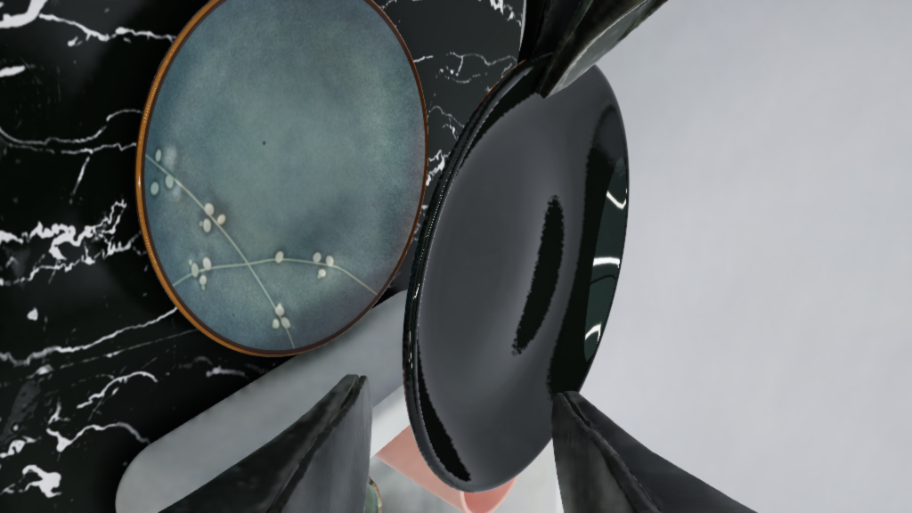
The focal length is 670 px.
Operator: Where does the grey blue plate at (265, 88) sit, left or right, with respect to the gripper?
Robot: Left
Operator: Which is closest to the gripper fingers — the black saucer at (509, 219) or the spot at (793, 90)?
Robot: The black saucer
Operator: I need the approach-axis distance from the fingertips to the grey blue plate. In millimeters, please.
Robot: 244 millimeters
